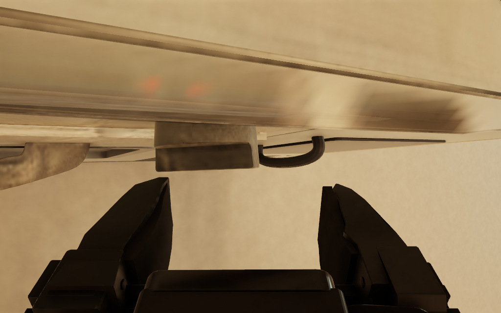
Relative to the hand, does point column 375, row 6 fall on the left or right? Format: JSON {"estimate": "right"}
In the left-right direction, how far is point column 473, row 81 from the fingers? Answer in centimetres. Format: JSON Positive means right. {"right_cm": 8.8}
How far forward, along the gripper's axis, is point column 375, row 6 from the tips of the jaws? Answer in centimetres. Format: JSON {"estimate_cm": 1.7}
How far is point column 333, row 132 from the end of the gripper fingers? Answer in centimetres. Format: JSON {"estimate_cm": 13.3}
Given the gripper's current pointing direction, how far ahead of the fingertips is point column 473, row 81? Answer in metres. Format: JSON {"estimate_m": 0.034}
